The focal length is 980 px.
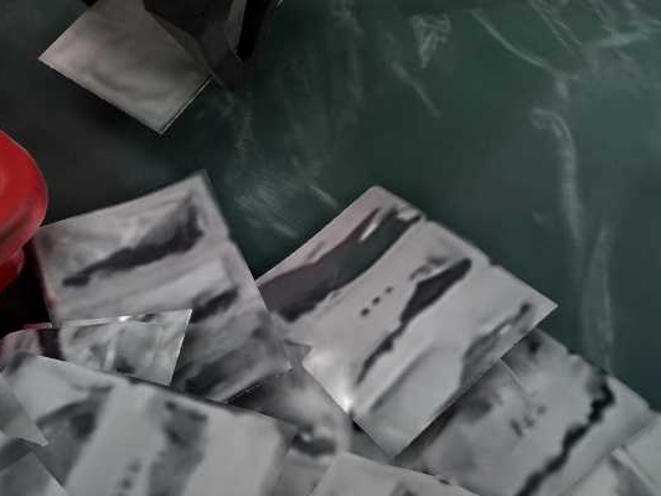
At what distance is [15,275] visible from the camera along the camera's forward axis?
33.7cm

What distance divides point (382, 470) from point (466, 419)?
1.35 inches

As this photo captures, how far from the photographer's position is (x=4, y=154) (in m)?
0.30

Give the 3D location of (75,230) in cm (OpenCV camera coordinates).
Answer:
(-8.5, -0.6, 32.7)

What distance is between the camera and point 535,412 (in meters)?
0.28

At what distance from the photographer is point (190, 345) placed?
0.986 feet

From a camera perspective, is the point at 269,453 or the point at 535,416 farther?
the point at 535,416

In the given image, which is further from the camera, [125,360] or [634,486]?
[125,360]

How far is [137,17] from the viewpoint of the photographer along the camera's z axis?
356 millimetres

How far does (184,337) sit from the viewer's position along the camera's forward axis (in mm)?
302

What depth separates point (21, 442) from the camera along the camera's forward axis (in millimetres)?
246

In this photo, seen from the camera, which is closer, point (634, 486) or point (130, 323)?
point (634, 486)

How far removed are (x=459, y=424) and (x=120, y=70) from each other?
171 mm

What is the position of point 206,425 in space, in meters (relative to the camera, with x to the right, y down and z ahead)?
(-0.032, 0.046, 0.256)

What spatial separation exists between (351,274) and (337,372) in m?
0.04

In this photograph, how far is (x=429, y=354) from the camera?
288 mm

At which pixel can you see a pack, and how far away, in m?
[385,327], 0.296 m

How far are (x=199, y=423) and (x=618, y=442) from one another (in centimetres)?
11.5
